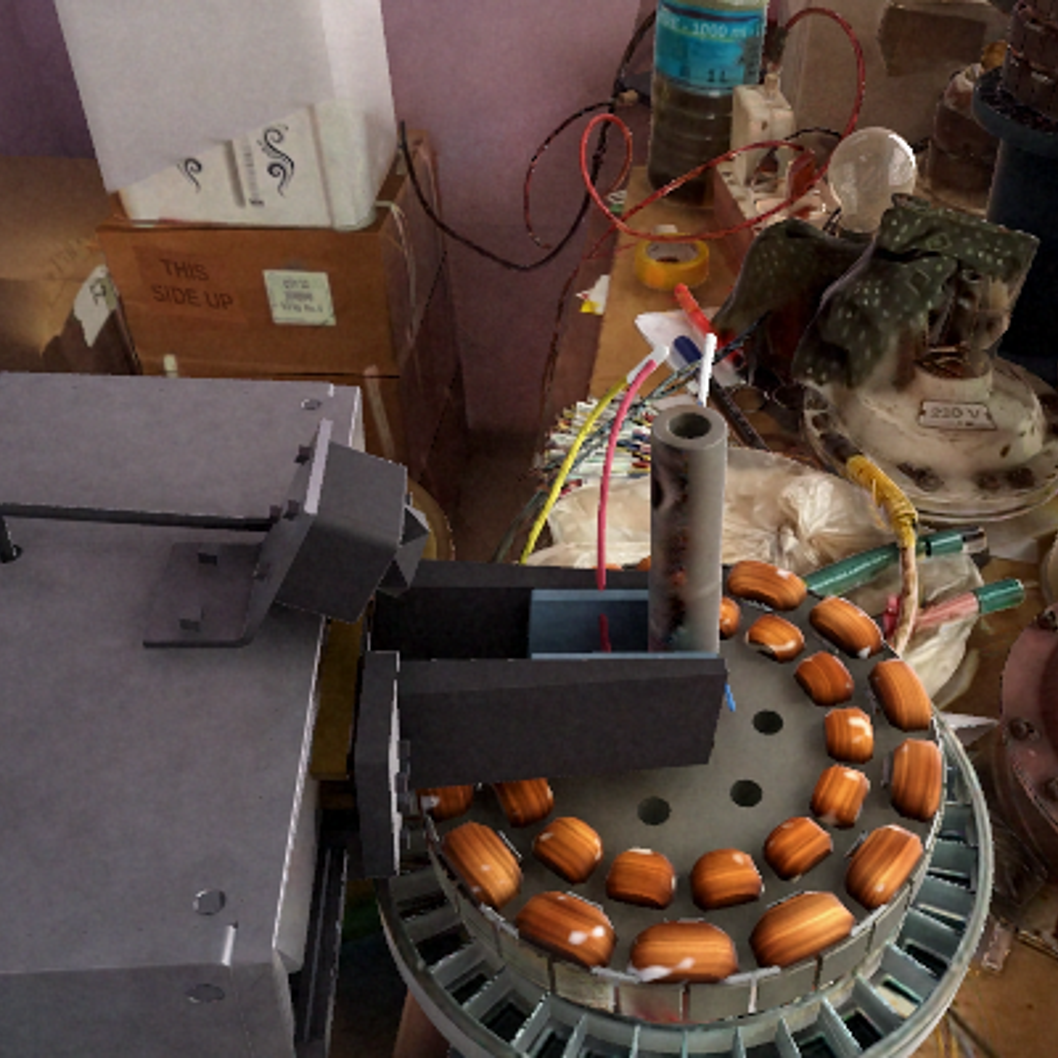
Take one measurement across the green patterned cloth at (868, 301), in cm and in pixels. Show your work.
Actual span ~ 11.5 cm
Edge pixels: (820, 392), (923, 198)
Apparent span = sqrt((923 - 820)**2 + (392 - 198)**2) = 220 px
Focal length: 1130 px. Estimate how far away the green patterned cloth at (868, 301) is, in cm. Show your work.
Distance from the camera = focal length * actual span / apparent span = 1130 * 11.5 / 220 = 59.1 cm
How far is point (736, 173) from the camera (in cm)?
87.4
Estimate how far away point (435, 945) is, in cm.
26.1
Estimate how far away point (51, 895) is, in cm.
16.8
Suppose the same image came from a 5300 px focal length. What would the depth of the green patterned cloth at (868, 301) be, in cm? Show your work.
Distance from the camera = focal length * actual span / apparent span = 5300 * 11.5 / 220 = 277.0 cm
